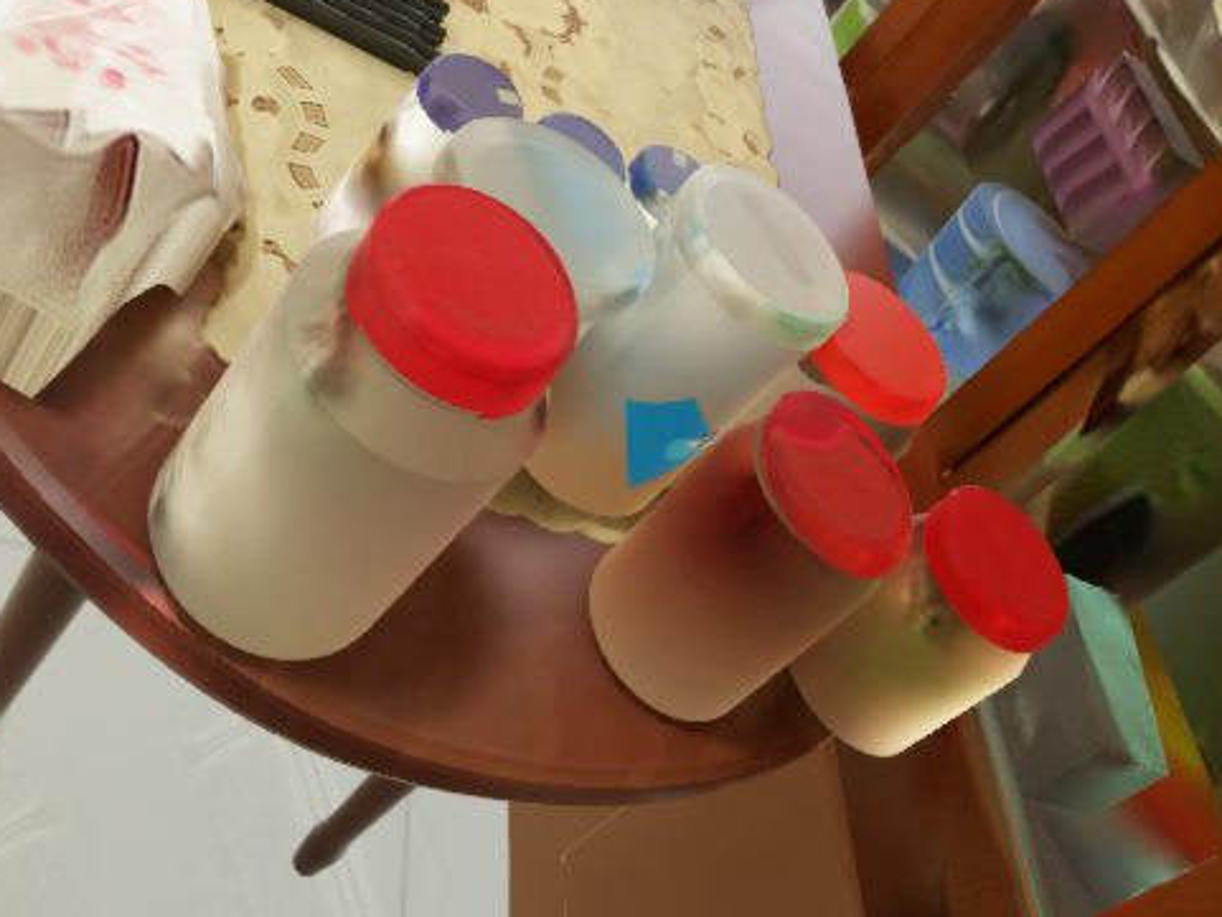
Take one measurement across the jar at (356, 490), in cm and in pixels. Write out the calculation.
Physical span ≈ 11.4 cm
Opposite edges: (223, 374), (434, 558)
Span in the image = √((434 - 223)² + (558 - 374)²) = 280 px
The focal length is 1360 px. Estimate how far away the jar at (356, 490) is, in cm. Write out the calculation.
Depth = focal length × physical span / span in the image = 1360 × 11.4 / 280 = 55.4 cm
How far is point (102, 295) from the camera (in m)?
0.596
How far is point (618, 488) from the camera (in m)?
0.750
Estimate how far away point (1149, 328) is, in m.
0.905
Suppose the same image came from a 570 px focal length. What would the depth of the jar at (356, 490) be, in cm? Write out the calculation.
Depth = focal length × physical span / span in the image = 570 × 11.4 / 280 = 23.2 cm
